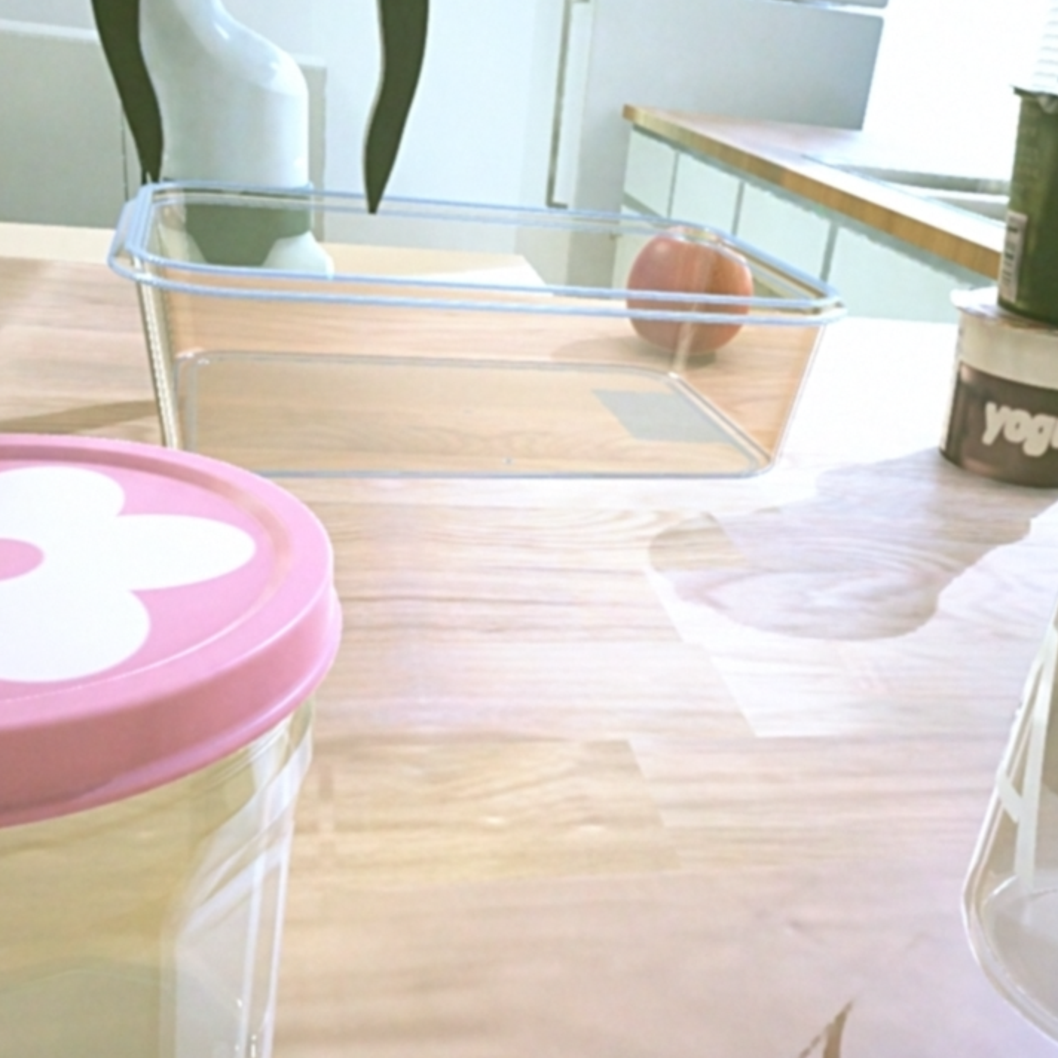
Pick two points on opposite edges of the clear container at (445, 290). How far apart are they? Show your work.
Physical size ≈ 24.5 cm
Edges: (141, 322), (809, 375)
Apparent size = √((809 - 141)² + (375 - 322)²) = 670 px
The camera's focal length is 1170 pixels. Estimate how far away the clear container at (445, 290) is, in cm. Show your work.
Distance = focal length · physical size / apparent size = 1170 · 24.5 / 670 = 42.8 cm
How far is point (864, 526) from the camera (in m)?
0.451
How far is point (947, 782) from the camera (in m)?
0.297
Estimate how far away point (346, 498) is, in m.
0.415
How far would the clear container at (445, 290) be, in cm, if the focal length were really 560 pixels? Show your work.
Distance = focal length · physical size / apparent size = 560 · 24.5 / 670 = 20.5 cm
